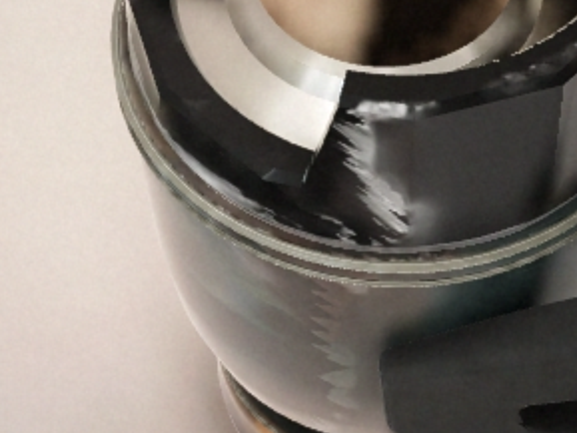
**How far does the camera sit from point (x=264, y=380)?**
Approximately 31.8 centimeters

**Could you estimate how far the glass container at (x=392, y=184) is from the camera?**
Approximately 27.3 centimeters

**I'm trying to tell which is farther from the camera, point (x=376, y=56) or point (x=40, y=210).**
Point (x=40, y=210)

**Is point (x=262, y=378) more distant from the camera than 10 centimeters? (Y/N)**
Y

**What's the camera depth reading for point (x=524, y=332)?**
Approximately 29.2 centimeters

